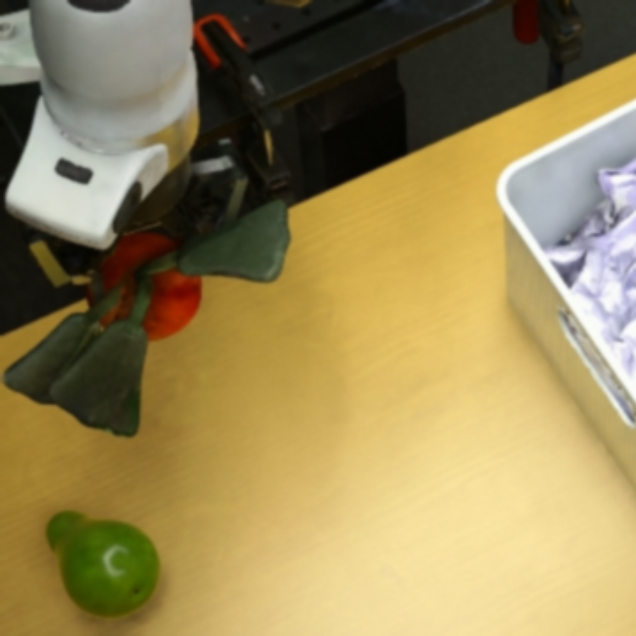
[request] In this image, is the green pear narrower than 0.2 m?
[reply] yes
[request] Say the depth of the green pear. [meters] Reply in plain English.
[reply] About 1.66 m from the camera.
